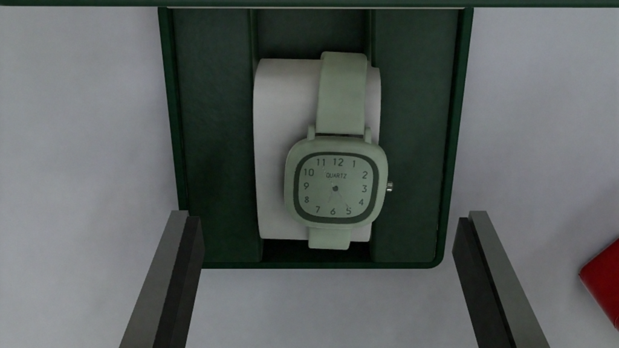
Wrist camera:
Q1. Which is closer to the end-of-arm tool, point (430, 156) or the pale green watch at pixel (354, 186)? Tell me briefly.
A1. That's the pale green watch at pixel (354, 186).

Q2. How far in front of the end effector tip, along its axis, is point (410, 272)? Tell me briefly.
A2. Estimated 8 centimeters.

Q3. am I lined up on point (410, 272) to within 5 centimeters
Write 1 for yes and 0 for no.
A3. 0

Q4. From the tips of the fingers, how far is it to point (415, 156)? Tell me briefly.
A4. About 8 centimeters.

